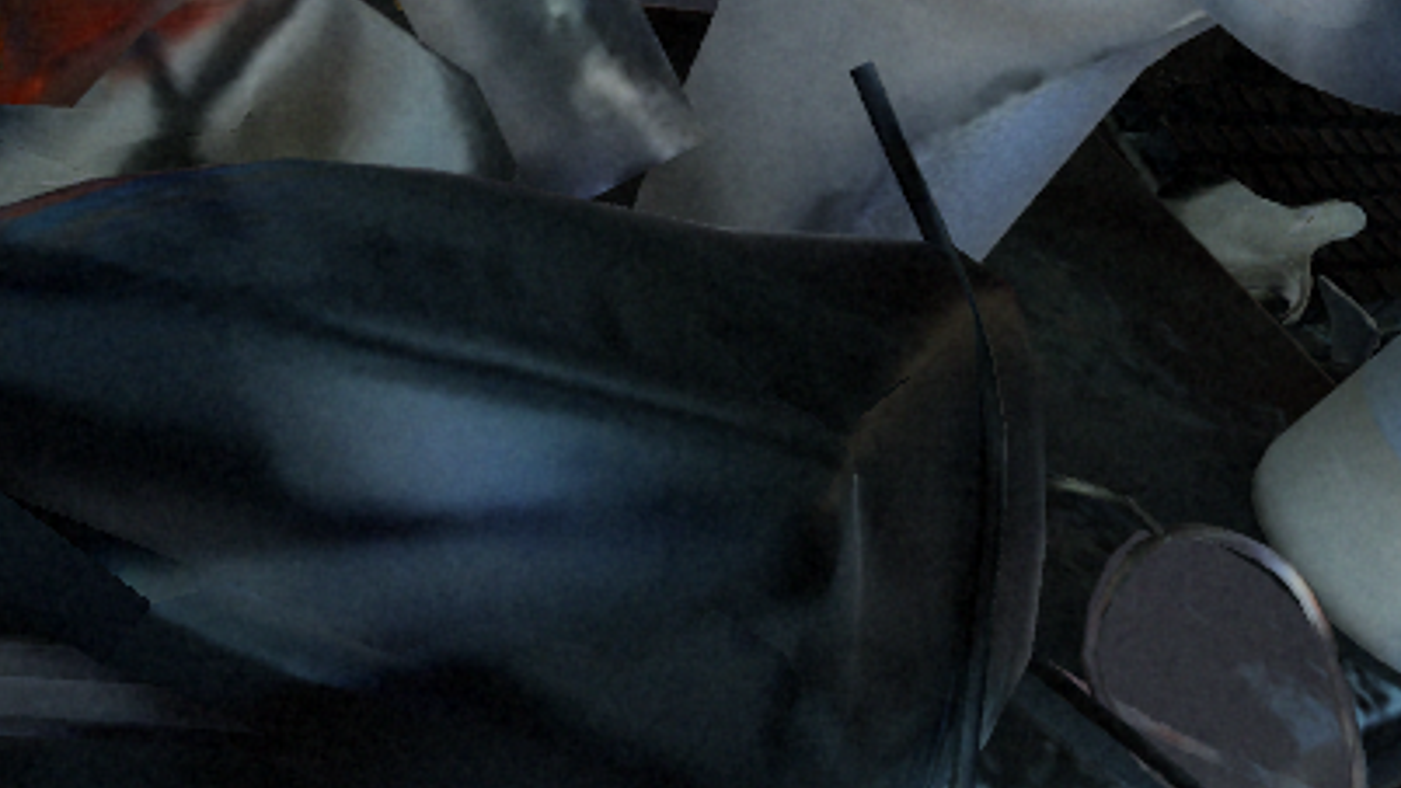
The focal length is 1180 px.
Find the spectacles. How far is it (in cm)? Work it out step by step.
Position in the image: (1200, 692)
Edges: (1136, 729), (1284, 558)
Size in pixels = sqrt((1284 - 1136)^2 + (729 - 558)^2) = 226 px
Physical size: about 4.5 cm
Distance = focal length * physical size / size in pixels = 1180 * 4.5 / 226 = 23.5 cm
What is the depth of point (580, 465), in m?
0.101
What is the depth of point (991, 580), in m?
0.166
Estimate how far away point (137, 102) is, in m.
0.161
